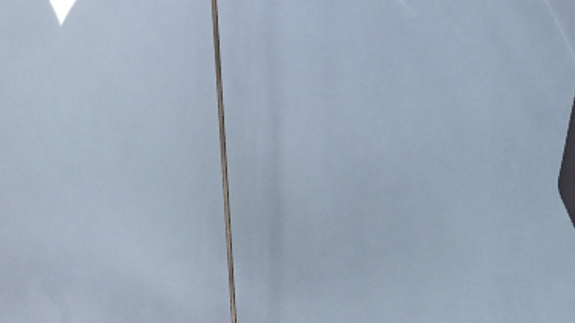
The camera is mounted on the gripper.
Q1. Along the viewing direction, how far away is the thin straw brush @ (226,201)? Answer in a sentence.
A1. Looking through the camera, the thin straw brush @ (226,201) is about 8.2 in away.

Q2. Seen from the camera, which is farther off, the point at (382,125) or the point at (36,190)? Answer in a sentence.
A2. For the point at (382,125) versus the point at (36,190), the deeper object is the point at (36,190).

Q3. Is the point at (184,164) less than 18 in away from where the picture was taken?
A3. yes

Q4. How far do you reckon the point at (413,136) is from the thin straw brush @ (226,201)? Answer in a sentence.
A4. The actual distance between the point at (413,136) and the thin straw brush @ (226,201) is close to 1.6 in.

Q5. what is distance of the point at (350,68) to the camera
Answer in a sentence.
A5. The point at (350,68) sits 8.2 in from the camera.

Q6. So is the point at (263,129) further from the camera than 20 in, would you say?
A6. no

Q7. How far is it from the point at (382,125) over to the point at (549,212)? Answer in a sentence.
A7. Between the point at (382,125) and the point at (549,212), the distance is 1.6 in.

